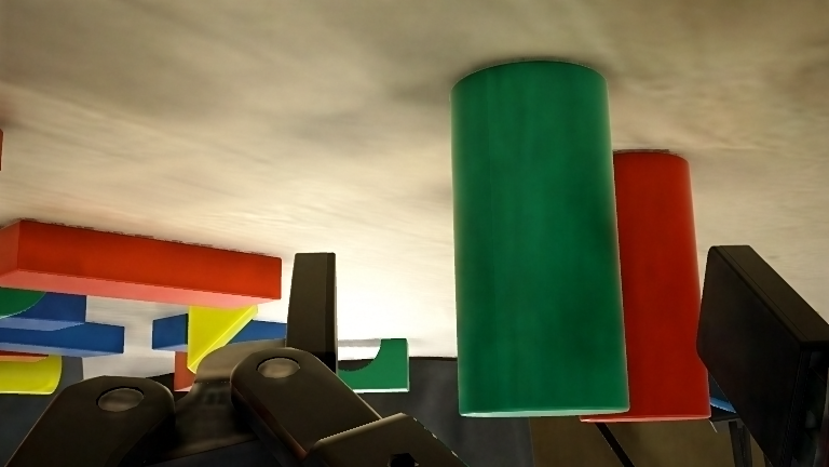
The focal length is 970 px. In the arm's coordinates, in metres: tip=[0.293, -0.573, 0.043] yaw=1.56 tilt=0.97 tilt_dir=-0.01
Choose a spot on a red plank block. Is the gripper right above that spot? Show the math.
Red plank block: pixel (165, 267)
Going straight down, the gripper lands at: (506, 93)
Error right in the picture ≈ -0.087 m
Error up in the picture ≈ -0.129 m
Picture right, in the arm's axes = (cos(yaw), sin(yaw)) = (cos(1.56), sin(1.56)) = (0.011, 1.000)
Picture up, in the arm's axes = (-sin(yaw), cos(yaw)) = (-1.000, 0.011)
Move = error right × picture right + error up × picture up = -0.087 × (0.011, 1.000) + (-0.129) × (-1.000, 0.011) = (0.128, -0.088) m
New position = tip + move = (0.293, -0.573) + (0.128, -0.088) = (0.421, -0.661) m
Length of the move = √(0.128² + (-0.088)²) = 0.155 m
Lined up (within 0.02 m)? 0.155 ≥ 0.02, so no
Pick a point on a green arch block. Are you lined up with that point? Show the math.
Green arch block: pixel (379, 374)
Going straight down, the gripper lands at: (506, 93)
Error right in the picture ≈ -0.011 m
Error up in the picture ≈ -0.406 m
Picture right, in the arm's axes = (cos(yaw), sin(yaw)) = (cos(1.56), sin(1.56)) = (0.011, 1.000)
Picture up, in the arm's axes = (-sin(yaw), cos(yaw)) = (-1.000, 0.011)
Move = error right × picture right + error up × picture up = -0.011 × (0.011, 1.000) + (-0.406) × (-1.000, 0.011) = (0.406, -0.015) m
New position = tip + move = (0.293, -0.573) + (0.406, -0.015) = (0.699, -0.588) m
Length of the move = √(0.406² + (-0.015)²) = 0.406 m
Lined up (within 0.02 m)? 0.406 ≥ 0.02, so no
